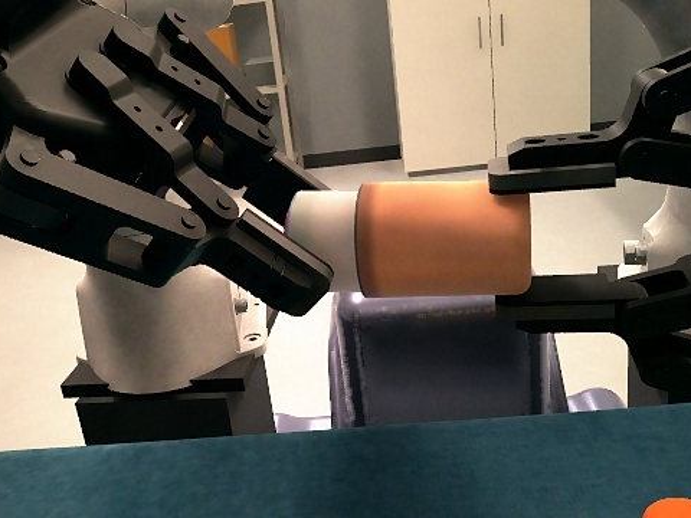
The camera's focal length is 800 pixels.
Q: Quick one: depth of the point at (491, 285)? Roughly is fine. Tell me briefly.
A: The depth of the point at (491, 285) is 26 cm.
Q: For this image, is the camera closer to the point at (16, 79) or not, when compared with the point at (141, 504)? (yes/no)
A: Yes.
Q: camera to the peach cylinder located at (400, 256) distance pls
Roughly is fine. Answer in a sentence.
A: The estimated depth of the peach cylinder located at (400, 256) from the camera is 26 cm.
Q: Is the point at (102, 225) more in the foreground than the point at (385, 481)? (yes/no)
A: Yes.
Q: The point at (15, 65) from the peach cylinder located at (400, 256), distance? Roughly is fine. Answer in a sentence.
A: The real-world distance between the point at (15, 65) and the peach cylinder located at (400, 256) is approximately 13 cm.
Q: what depth is the point at (318, 239) at
Roughly is fine. Answer in a sentence.
A: Seen from the camera, the point at (318, 239) lies at a depth of 26 cm.
Q: Quick one: depth of the white cylinder located at (321, 229)? Roughly is fine. Answer in a sentence.
A: The z-distance from the camera to the white cylinder located at (321, 229) is 26 cm.
